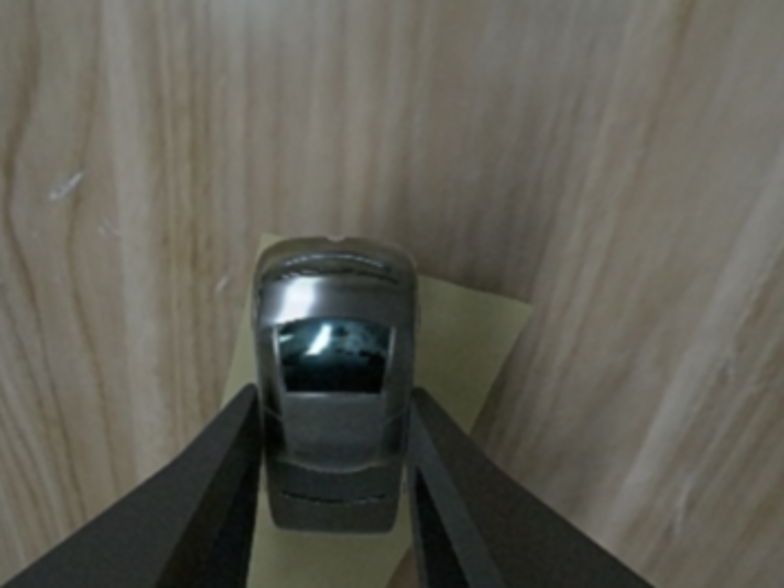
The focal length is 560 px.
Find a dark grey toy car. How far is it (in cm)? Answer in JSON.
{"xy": [307, 300], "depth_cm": 9.8}
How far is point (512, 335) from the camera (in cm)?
16.6
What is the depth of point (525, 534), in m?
0.063
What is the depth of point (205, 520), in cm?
7.1
